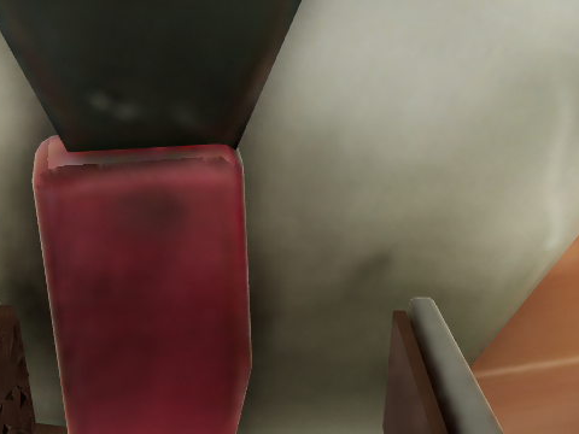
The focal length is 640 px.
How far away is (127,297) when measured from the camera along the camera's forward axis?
10.1cm

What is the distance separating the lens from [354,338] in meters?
0.14

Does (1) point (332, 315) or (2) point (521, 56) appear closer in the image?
(2) point (521, 56)

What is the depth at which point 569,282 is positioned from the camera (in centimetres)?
15.5

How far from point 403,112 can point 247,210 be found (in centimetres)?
3.1

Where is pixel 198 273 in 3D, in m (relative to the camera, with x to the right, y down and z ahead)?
(-0.014, 0.009, 0.101)

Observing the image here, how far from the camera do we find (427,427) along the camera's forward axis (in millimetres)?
80

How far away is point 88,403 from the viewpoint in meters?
0.12

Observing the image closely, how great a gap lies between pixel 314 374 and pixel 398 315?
51mm

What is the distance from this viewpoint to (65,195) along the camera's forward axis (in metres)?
0.09

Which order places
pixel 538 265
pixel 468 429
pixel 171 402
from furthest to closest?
pixel 538 265
pixel 171 402
pixel 468 429

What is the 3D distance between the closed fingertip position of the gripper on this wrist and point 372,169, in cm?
4.4

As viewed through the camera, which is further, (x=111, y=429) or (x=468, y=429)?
(x=111, y=429)

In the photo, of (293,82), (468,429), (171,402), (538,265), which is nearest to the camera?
(468,429)

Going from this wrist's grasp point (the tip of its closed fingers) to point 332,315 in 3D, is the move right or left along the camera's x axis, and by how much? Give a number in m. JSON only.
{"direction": "right", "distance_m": 0.023}

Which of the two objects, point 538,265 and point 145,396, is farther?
point 538,265

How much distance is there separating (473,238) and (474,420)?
59mm

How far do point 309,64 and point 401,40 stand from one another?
0.58 inches

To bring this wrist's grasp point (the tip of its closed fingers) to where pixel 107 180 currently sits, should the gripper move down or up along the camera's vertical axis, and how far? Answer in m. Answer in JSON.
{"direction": "up", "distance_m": 0.030}

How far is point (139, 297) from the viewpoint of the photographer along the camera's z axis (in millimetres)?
102

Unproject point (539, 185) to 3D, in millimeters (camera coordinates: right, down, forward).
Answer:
(49, -6, 126)

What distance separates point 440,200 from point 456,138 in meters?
0.01

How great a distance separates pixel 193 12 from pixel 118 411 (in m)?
0.07

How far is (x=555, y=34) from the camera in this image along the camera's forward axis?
0.10m

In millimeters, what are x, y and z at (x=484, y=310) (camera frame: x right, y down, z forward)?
(44, 21, 148)

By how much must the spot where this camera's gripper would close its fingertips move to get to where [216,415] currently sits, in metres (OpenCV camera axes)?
(-0.001, 0.014, 0.017)

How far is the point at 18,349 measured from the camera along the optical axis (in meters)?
0.10
